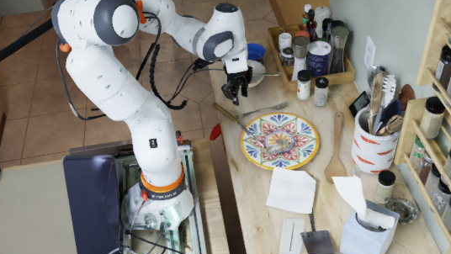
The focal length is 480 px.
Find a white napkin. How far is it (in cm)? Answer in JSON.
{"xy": [289, 187], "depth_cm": 153.5}
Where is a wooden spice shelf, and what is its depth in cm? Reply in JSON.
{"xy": [436, 38], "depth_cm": 103.7}
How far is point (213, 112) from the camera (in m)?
3.103
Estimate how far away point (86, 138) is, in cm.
298.3
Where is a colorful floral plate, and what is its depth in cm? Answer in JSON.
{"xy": [298, 138], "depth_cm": 167.3}
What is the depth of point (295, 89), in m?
1.837
